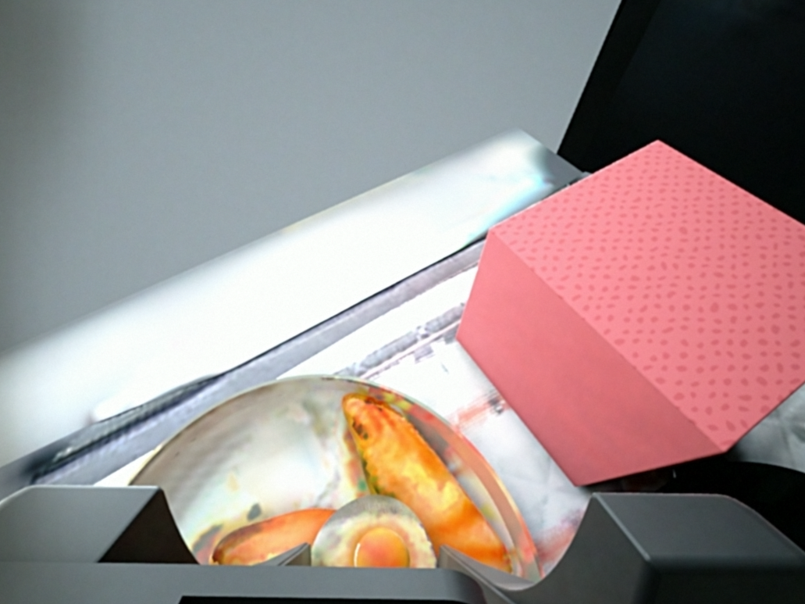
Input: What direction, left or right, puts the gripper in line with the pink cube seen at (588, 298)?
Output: Right
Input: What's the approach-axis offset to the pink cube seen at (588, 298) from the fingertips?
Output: Approximately 16 millimeters
